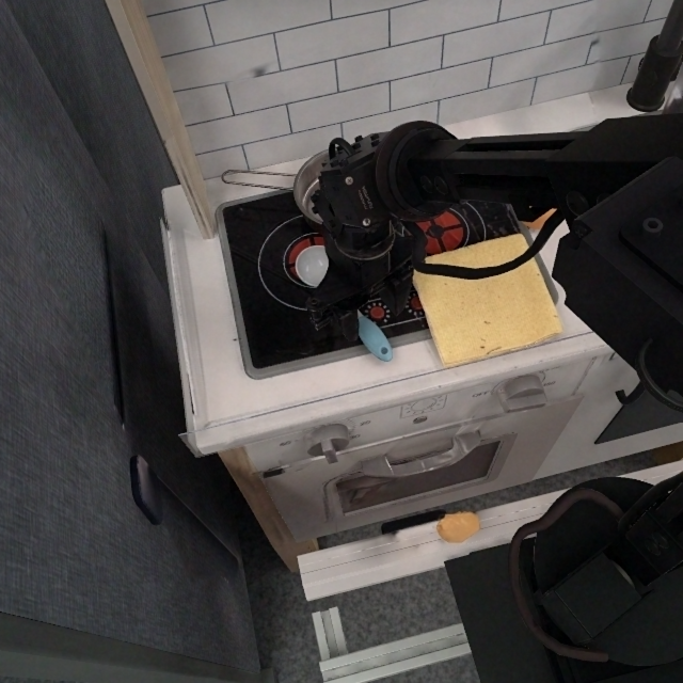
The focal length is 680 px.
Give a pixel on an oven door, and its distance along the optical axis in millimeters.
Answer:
(411, 465), 688 millimeters

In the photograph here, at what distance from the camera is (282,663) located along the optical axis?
106.0 cm

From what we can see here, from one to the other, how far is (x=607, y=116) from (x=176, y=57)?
1.396 ft

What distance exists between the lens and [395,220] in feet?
1.61

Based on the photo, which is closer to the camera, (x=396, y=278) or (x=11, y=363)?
(x=11, y=363)

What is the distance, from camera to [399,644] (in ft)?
1.55

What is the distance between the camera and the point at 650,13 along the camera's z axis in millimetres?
639

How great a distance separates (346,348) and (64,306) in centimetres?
23.4

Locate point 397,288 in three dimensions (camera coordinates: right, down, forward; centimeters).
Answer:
(4.2, -4.0, 51.9)

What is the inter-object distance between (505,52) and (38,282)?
0.46 metres

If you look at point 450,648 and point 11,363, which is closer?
point 11,363

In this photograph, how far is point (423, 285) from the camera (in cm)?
59.6

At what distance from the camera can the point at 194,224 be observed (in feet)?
2.17

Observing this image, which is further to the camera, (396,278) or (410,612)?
(410,612)

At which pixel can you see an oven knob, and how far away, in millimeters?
(519, 396), 614 millimeters

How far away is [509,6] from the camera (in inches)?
23.44

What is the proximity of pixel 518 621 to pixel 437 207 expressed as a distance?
303 mm

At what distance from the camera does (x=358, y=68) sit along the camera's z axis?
2.013ft

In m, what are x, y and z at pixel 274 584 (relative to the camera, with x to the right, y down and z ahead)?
(-0.109, 0.396, 1.115)
